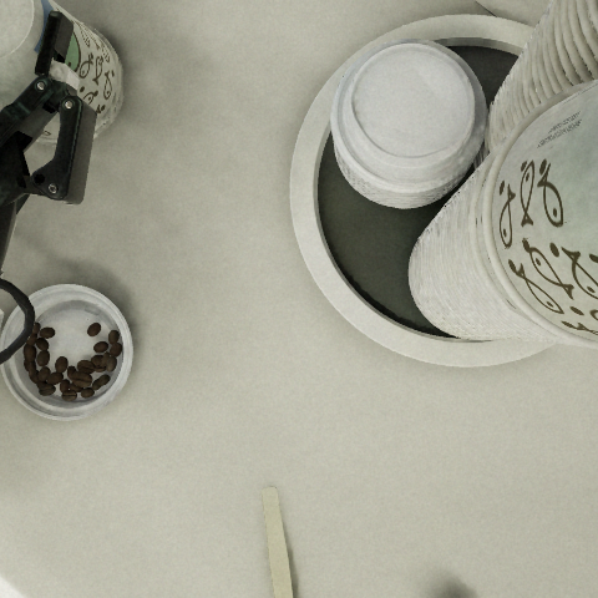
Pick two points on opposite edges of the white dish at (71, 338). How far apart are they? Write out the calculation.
Actual span ≈ 9.4 cm
Opposite edges: (45, 417), (97, 291)
Span in pixels = √((97 - 45)² + (417 - 291)²) = 136 px
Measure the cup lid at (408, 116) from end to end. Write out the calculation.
Actual span ≈ 9.2 cm
Opposite edges: (353, 171), (464, 61)
Span in pixels = √((464 - 353)² + (171 - 61)²) = 156 px
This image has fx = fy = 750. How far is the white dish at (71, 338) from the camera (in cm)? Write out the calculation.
Distance = focal length × actual span / span in pixels = 750 × 9.4 / 136 = 51.8 cm
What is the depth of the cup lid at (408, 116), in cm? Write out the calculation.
Distance = focal length × actual span / span in pixels = 750 × 9.2 / 156 = 44.2 cm
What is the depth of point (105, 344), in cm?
52.0
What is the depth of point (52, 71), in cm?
42.4
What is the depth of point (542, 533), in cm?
50.9
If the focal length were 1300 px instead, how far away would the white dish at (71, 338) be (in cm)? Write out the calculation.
Distance = focal length × actual span / span in pixels = 1300 × 9.4 / 136 = 89.9 cm
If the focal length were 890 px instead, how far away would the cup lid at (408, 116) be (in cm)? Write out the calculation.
Distance = focal length × actual span / span in pixels = 890 × 9.2 / 156 = 52.5 cm
